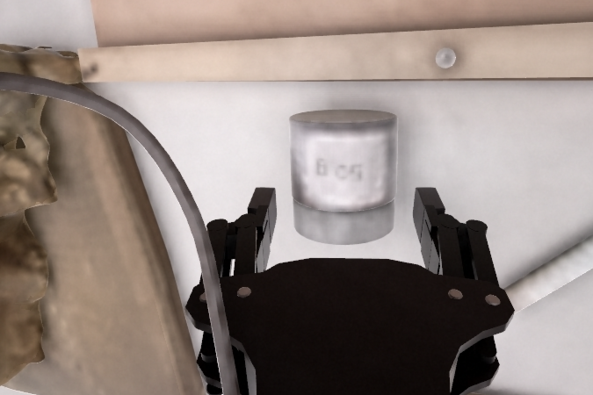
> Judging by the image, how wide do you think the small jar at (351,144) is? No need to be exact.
5cm
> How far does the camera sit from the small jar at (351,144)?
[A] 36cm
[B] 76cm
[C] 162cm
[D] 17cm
D
